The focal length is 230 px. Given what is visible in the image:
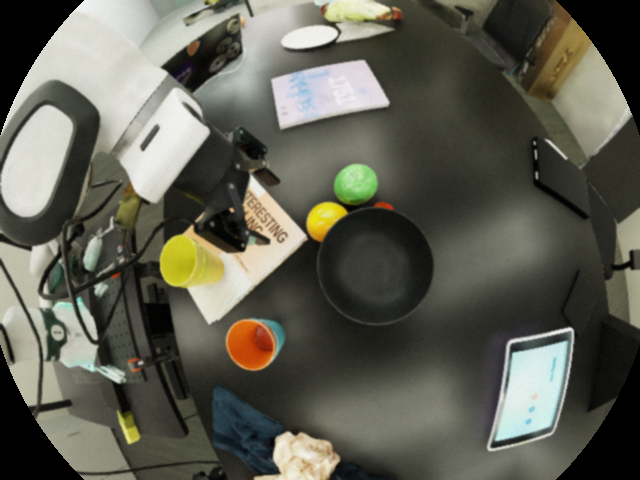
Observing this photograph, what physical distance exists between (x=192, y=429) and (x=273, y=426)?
1.303m

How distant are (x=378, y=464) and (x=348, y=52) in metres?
1.095

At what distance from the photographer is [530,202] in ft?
1.300

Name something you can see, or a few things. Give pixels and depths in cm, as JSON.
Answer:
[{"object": "black bowl", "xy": [388, 261], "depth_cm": 37.5}, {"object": "yellow cup", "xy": [181, 263], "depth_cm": 34.5}, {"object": "white blue book", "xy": [349, 88], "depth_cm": 50.4}, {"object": "white tablet", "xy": [523, 405], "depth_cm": 25.1}]

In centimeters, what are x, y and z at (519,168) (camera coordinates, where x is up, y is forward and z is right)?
(18.3, 41.9, 51.1)

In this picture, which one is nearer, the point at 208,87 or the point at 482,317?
the point at 482,317

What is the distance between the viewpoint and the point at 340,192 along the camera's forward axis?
0.393 metres

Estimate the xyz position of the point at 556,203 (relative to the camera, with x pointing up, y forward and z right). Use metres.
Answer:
(0.098, 0.384, 0.634)

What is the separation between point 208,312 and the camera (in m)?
0.379

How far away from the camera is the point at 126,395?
13.20 inches

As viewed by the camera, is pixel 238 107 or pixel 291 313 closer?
pixel 291 313

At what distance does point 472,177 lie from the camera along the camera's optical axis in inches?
16.85

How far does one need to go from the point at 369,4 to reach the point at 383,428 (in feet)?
4.020

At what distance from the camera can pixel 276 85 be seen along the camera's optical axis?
53.6cm

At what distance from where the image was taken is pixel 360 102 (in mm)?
487

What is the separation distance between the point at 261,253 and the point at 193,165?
23.6cm

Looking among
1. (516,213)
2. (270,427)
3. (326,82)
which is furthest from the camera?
(326,82)

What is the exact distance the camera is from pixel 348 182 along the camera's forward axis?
0.378 meters
